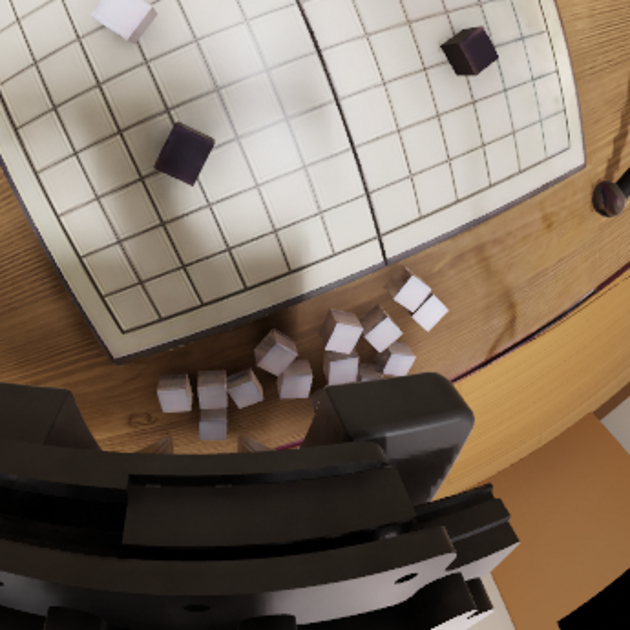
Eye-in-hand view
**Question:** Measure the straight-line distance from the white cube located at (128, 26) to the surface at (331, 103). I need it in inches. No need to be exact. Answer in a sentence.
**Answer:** They're about 2 in apart.

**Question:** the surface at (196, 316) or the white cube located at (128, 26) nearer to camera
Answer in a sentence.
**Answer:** The white cube located at (128, 26) is nearer.

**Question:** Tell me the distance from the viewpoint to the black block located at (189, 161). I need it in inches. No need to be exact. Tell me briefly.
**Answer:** Estimated at 3 in.

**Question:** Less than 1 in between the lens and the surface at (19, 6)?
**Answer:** no

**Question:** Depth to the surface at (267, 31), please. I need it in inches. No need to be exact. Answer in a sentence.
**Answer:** The surface at (267, 31) sits about 3 in away.

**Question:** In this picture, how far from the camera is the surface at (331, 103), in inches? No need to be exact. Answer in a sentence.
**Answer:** I'd say 4 in.

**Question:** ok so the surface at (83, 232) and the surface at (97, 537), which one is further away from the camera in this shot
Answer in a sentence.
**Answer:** The surface at (83, 232) is the farther one.

